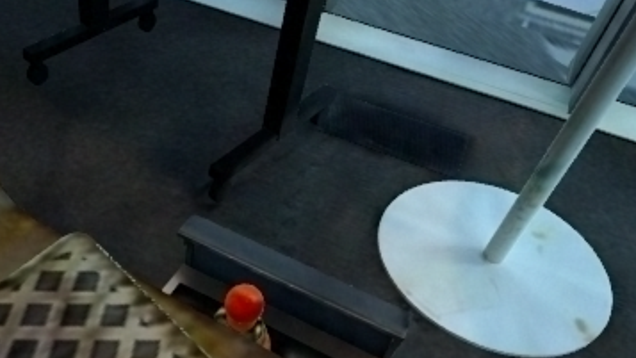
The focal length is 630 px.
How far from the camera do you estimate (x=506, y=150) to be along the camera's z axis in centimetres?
212.1

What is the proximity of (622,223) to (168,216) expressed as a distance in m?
1.28

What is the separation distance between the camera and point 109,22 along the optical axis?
2.03 m

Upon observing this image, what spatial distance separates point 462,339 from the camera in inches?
59.24

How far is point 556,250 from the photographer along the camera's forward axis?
1.79 meters

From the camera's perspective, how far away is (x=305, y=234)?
1.66m

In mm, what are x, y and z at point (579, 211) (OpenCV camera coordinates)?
(730, 102, 1960)

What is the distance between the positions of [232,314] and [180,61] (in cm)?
156.6

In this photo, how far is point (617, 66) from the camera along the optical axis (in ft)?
4.42

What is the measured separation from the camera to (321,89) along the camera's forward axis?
6.444ft

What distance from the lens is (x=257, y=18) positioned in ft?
8.04

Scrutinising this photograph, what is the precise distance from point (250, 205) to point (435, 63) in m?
1.05

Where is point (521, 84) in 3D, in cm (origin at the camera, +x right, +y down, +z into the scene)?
(68.8, -31.7, 242.2)

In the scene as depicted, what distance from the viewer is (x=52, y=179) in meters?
1.62

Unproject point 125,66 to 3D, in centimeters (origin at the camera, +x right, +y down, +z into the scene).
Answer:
(-64.5, -37.5, 207.9)

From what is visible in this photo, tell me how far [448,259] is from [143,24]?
1.31 metres

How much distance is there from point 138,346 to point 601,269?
159.8cm
